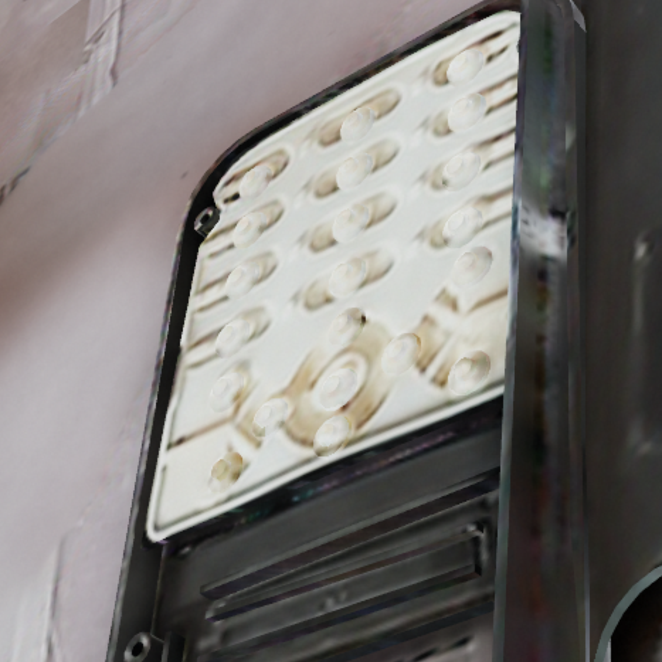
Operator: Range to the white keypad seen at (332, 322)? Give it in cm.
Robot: 14.3
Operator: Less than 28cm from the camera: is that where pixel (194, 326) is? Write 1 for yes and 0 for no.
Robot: 1
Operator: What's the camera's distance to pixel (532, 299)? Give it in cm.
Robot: 12.3
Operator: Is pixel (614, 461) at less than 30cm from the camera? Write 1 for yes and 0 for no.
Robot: 1
